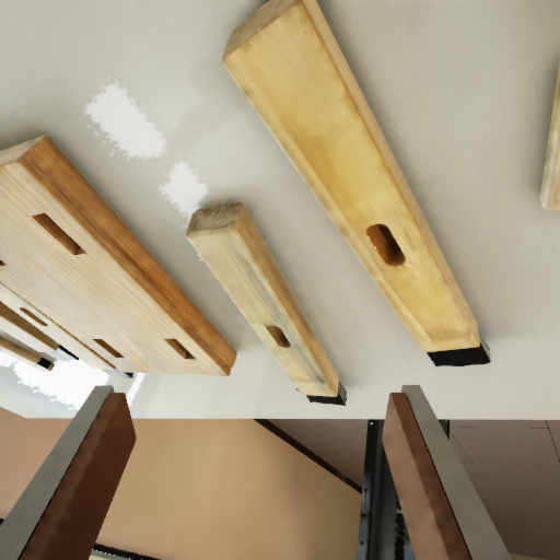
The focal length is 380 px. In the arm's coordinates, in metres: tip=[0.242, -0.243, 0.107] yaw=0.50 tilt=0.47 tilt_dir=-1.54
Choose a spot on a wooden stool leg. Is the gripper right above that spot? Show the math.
Wooden stool leg: at (281, 59)
Going straight down, the gripper lands at: (329, 145)
Gap right in the picture ≈ -0.019 m
Gap up in the picture ≈ 0.030 m
Picture right, in the arm's axes = (cos(yaw), sin(yaw)) = (cos(0.50), sin(0.50)) = (0.878, 0.479)
Picture up, in the arm's axes = (-sin(yaw), cos(yaw)) = (-0.479, 0.878)
Move = gap right × picture right + gap up × picture up = -0.019 × (0.878, 0.479) + 0.030 × (-0.479, 0.878) = (-0.031, 0.017) m
Goal = tip + move = (0.242, -0.243) + (-0.031, 0.017) = (0.211, -0.226) m
Distance to move = √((-0.031)² + 0.017²) = 0.035 m
Lined up (within 0.02 m)? 0.035 ≥ 0.02, so no
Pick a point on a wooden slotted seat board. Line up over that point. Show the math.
Wooden slotted seat board: at (152, 329)
Going straight down, the gripper lands at: (329, 145)
Gap right in the picture ≈ -0.125 m
Gap up in the picture ≈ -0.179 m
Picture right, in the arm's axes = (cos(yaw), sin(yaw)) = (cos(0.50), sin(0.50)) = (0.878, 0.479)
Picture up, in the arm's axes = (-sin(yaw), cos(yaw)) = (-0.479, 0.878)
Move = gap right × picture right + gap up × picture up = -0.125 × (0.878, 0.479) + (-0.179) × (-0.479, 0.878) = (-0.024, -0.217) m
Goal = tip + move = (0.242, -0.243) + (-0.024, -0.217) = (0.218, -0.460) m
Distance to move = √((-0.024)² + (-0.217)²) = 0.218 m
Lined up already (within 0.02 m)? 0.218 ≥ 0.02, so no
